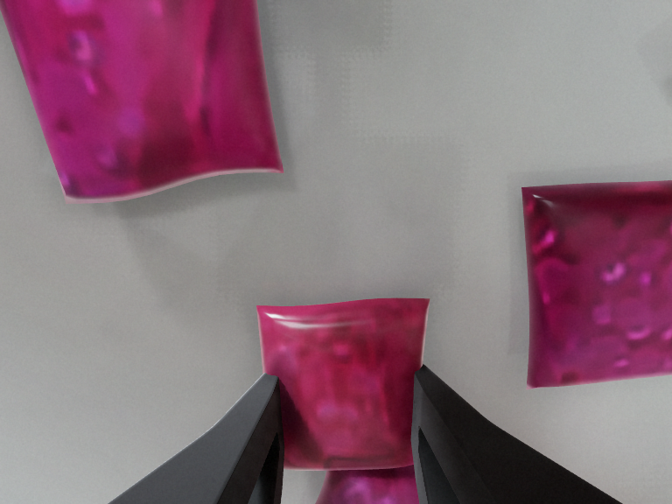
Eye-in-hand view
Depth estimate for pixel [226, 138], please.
8.0cm
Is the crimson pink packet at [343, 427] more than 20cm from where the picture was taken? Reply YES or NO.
NO
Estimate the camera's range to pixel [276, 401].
9.8cm
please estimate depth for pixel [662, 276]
9.2cm
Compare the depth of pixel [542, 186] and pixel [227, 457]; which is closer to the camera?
pixel [227, 457]
